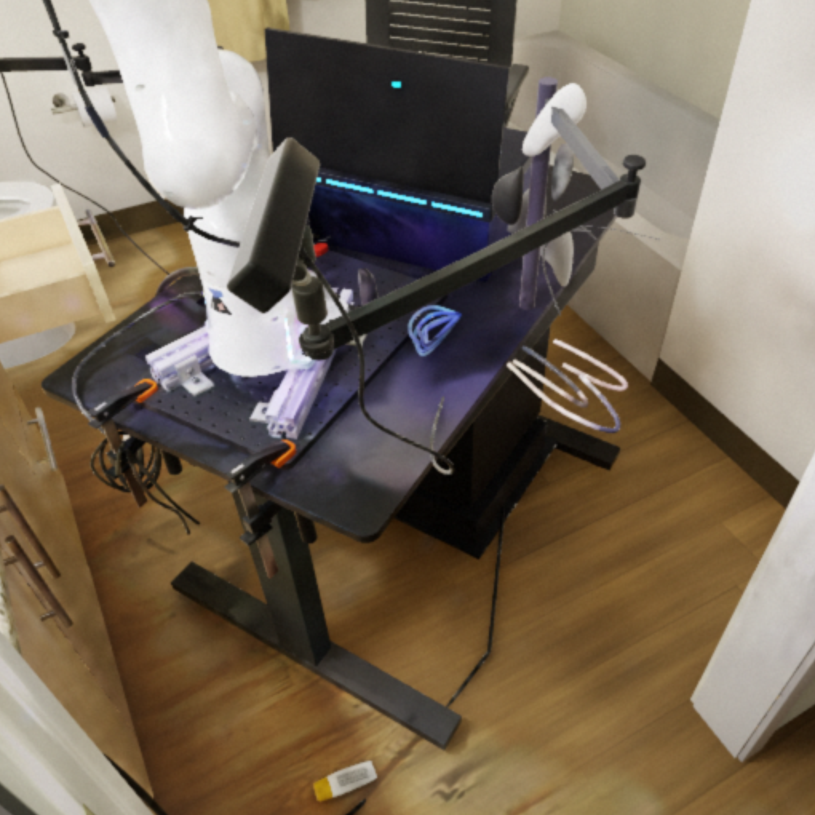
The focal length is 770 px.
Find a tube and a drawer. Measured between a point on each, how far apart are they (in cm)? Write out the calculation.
Tube: pixel (337, 785), depth ≈ 142.5 cm
Drawer: pixel (45, 261), depth ≈ 144.0 cm
Offset in the image plane ≈ 111.2 cm
Depth offset = 144.0 - 142.5 = 1.5 cm
Total distance = √(offset in the image plane² + depth offset²) = √(111.2² + 1.5²) = 111.2 cm
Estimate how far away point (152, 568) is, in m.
1.78
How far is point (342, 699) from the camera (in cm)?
156.5
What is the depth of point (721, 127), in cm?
167.5
